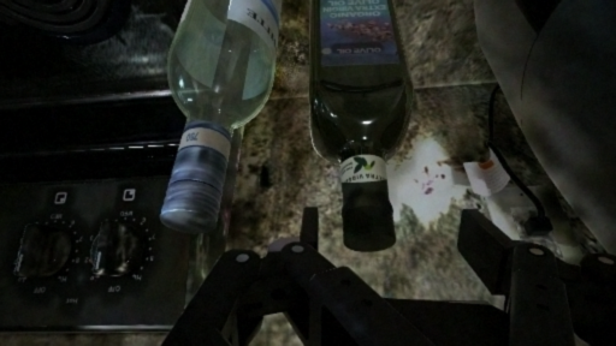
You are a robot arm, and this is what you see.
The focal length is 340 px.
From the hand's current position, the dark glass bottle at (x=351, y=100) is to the left.
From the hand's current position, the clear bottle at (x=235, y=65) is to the left.
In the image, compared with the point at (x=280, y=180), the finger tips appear lower.
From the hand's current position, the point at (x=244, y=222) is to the left.
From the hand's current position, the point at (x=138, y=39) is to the left.
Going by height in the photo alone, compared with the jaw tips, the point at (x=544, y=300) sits lower.
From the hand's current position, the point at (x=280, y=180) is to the left.
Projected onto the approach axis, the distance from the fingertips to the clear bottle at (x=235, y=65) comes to 6.8 centimeters.
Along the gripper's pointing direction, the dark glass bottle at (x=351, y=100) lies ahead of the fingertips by 7.2 centimeters.
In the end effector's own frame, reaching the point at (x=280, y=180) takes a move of 8.3 centimeters left, 7.0 centimeters down and 26.1 centimeters forward.
